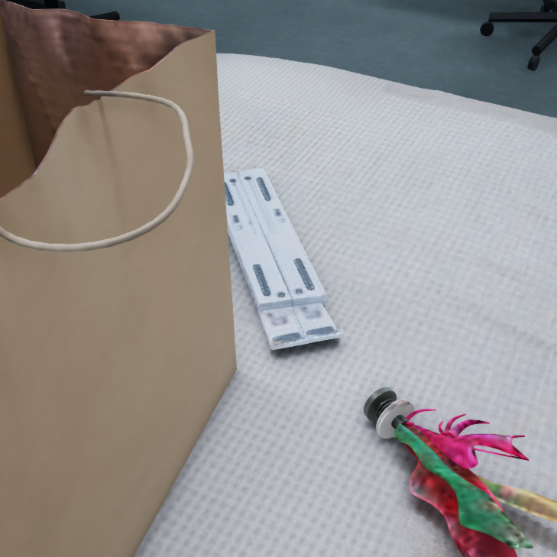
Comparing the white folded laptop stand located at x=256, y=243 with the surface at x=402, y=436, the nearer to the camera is the surface at x=402, y=436.
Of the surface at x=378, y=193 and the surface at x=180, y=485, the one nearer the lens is the surface at x=180, y=485.
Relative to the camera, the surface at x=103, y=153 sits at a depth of 33.6 centimeters.
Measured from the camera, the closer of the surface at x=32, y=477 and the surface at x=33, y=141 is the surface at x=32, y=477.
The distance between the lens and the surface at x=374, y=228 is 71.7 centimeters.
